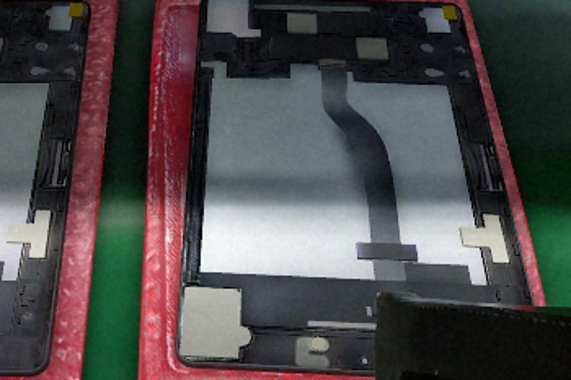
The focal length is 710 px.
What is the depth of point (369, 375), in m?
0.309
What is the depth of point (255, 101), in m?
0.400
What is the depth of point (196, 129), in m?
0.387
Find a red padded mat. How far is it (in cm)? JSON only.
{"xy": [170, 116], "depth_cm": 39.9}
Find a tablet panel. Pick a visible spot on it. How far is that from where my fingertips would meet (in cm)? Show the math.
Where the fingertips would meet: pixel (143, 338), depth ~ 10.0 cm
Tablet panel: pixel (320, 110), depth ~ 39.6 cm
Ahead = object depth - fingertip depth = 39.6 - 10.0 = 29.6 cm
Right of the fingertips ~ 8.2 cm
Down from the fingertips ~ -8.1 cm
Straight-line distance = sqrt(ahead**2 + right**2 + down**2) = sqrt(29.6**2 + 8.2**2 + (-8.1)**2) = 31.8 cm
